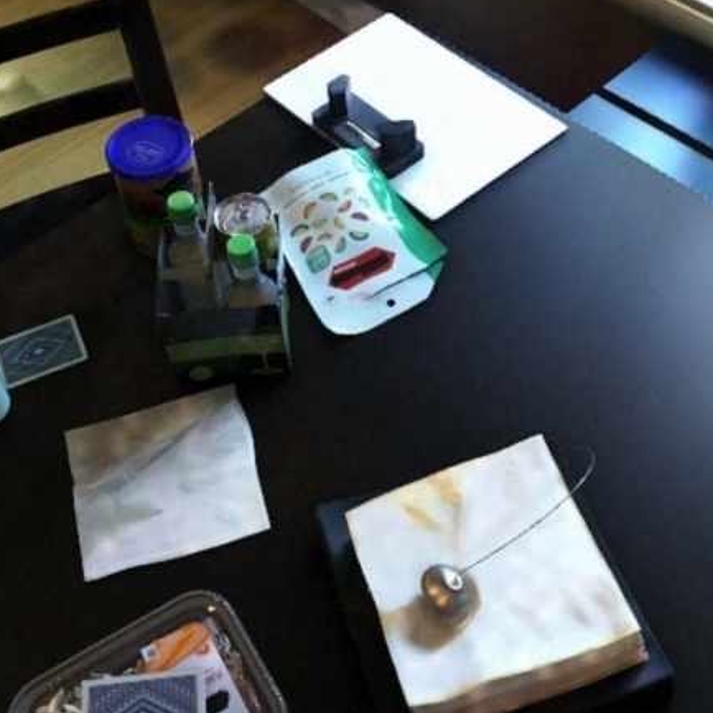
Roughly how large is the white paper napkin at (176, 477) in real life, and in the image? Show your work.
Physical size ≈ 16.8 cm
Edge pixels: (74, 506), (255, 456)
Size in the image = sqrt((255 - 74)^2 + (506 - 456)^2) = 188 px
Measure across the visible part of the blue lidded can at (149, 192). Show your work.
Physical size ≈ 8.3 cm
Edge pixels: (122, 202), (198, 177)
Size in the image = sqrt((198 - 122)^2 + (202 - 177)^2) = 80 px
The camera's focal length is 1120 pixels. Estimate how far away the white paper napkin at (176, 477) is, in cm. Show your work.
Distance from the camera = focal length * physical size / size in the image = 1120 * 16.8 / 188 = 100.1 cm
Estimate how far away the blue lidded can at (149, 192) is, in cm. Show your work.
Distance from the camera = focal length * physical size / size in the image = 1120 * 8.3 / 80 = 116.2 cm
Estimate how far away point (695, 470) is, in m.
0.962
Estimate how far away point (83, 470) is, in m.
1.030
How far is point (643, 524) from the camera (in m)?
0.935
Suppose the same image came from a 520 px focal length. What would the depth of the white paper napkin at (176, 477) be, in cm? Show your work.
Distance from the camera = focal length * physical size / size in the image = 520 * 16.8 / 188 = 46.5 cm
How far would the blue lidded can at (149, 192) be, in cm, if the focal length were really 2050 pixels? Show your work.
Distance from the camera = focal length * physical size / size in the image = 2050 * 8.3 / 80 = 212.7 cm
